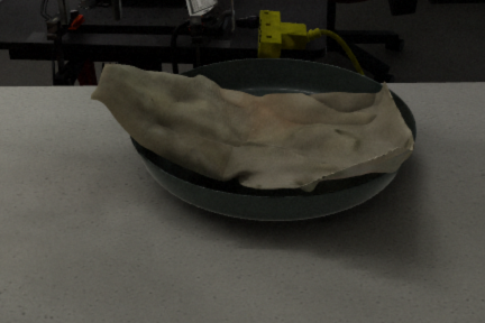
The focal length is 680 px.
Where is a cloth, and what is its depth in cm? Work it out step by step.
Pixel: (152, 107)
Endpoints: (118, 121), (414, 141)
Size in the image = sqrt((414 - 118)^2 + (141 - 121)^2) = 297 px
Actual size: about 24.0 cm
Depth = focal length * actual size / size in the image = 680 * 24.0 / 297 = 54.9 cm
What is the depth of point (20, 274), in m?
0.495
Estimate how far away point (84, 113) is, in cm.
71.2
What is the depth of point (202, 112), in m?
0.624
